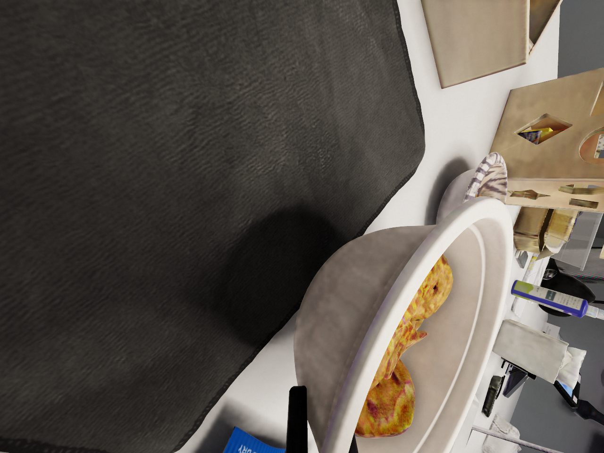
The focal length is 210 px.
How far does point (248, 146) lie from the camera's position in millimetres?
113

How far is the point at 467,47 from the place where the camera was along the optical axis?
0.572 ft

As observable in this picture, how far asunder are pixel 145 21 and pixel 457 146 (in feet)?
1.013

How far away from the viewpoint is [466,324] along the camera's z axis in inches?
5.60

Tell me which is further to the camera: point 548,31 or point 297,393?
point 548,31

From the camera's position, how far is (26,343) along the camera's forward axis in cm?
8.0

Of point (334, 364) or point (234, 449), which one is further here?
point (234, 449)

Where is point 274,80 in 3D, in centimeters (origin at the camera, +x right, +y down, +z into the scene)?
(-1.5, -8.0, 11.4)

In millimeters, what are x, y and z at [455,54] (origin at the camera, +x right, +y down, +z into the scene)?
(134, -151, 182)

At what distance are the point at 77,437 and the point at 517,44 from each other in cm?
35.8

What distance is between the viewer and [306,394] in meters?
0.078

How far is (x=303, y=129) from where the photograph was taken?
0.130 m

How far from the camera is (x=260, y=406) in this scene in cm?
15.8

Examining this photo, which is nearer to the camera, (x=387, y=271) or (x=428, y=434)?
(x=387, y=271)

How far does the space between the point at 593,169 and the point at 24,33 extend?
1.491 feet

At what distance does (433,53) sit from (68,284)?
0.301 metres

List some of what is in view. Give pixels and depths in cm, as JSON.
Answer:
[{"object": "tissue box", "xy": [545, 352], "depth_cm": 59.8}, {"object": "spray bottle", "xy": [572, 303], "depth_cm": 55.7}]

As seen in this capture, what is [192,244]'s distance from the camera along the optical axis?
10.7cm
